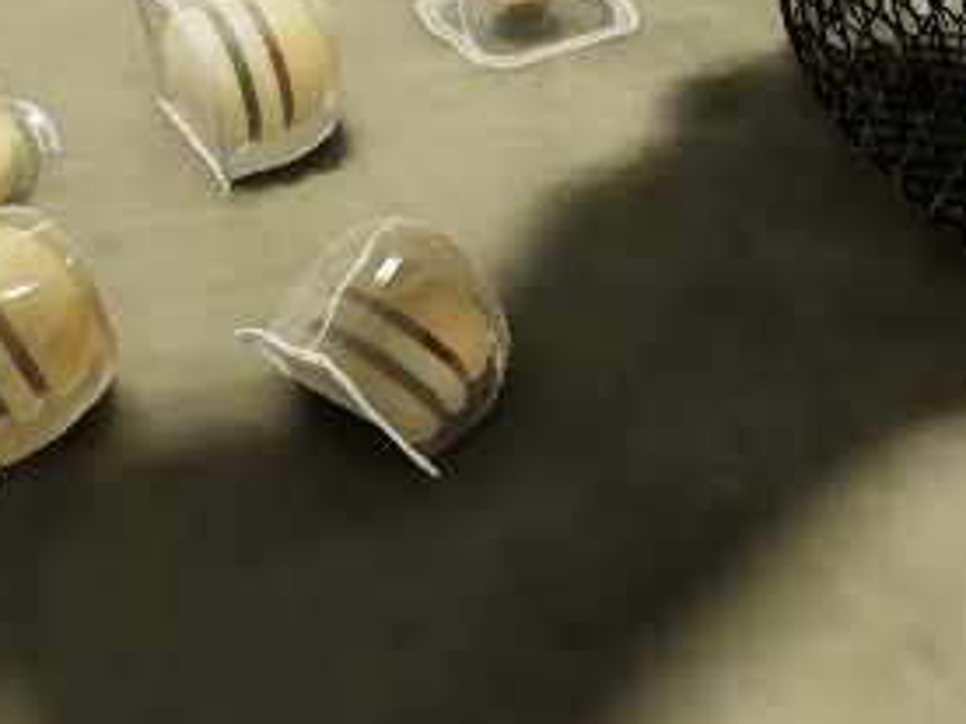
The breadth of the wrapped food at (386, 285) is about 3.5 cm.
As far as I can tell, the clear plastic packaging at (509, 15) is 35.9 cm from the camera.
